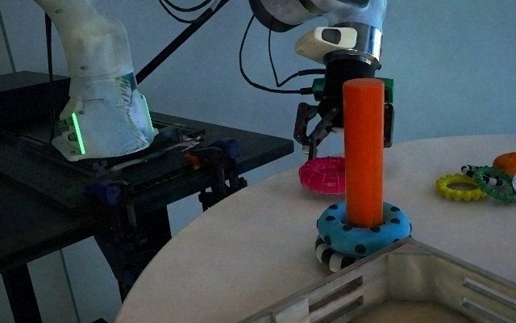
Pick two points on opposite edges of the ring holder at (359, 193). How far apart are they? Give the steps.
Actual size ≈ 3.7 cm
Opposite edges: (345, 153), (382, 153)
Size in pixels = 382 - 345 = 37 px
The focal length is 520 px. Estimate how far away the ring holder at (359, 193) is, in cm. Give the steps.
Distance = focal length * actual size / size in pixels = 520 * 3.7 / 37 = 52.0 cm
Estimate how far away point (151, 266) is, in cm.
59.5
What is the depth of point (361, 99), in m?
0.49
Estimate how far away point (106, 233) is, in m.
0.82
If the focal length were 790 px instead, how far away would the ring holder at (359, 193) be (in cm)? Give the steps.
Distance = focal length * actual size / size in pixels = 790 * 3.7 / 37 = 79.0 cm
